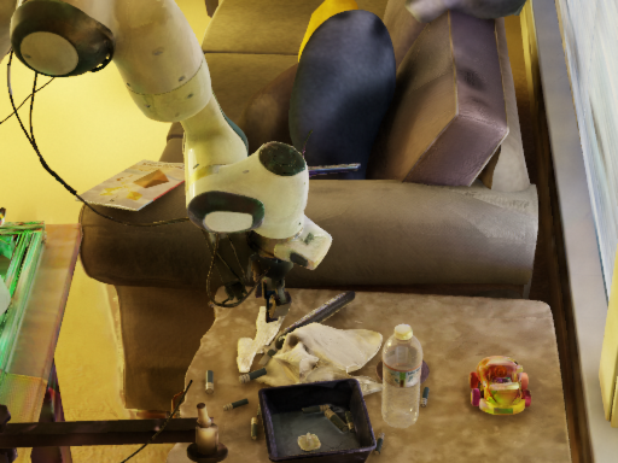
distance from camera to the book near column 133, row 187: 7.5 feet
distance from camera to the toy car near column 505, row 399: 6.2 feet
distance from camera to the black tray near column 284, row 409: 6.3 feet
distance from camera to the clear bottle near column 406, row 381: 6.0 feet
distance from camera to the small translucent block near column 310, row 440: 6.1 feet
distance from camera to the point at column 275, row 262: 5.7 feet
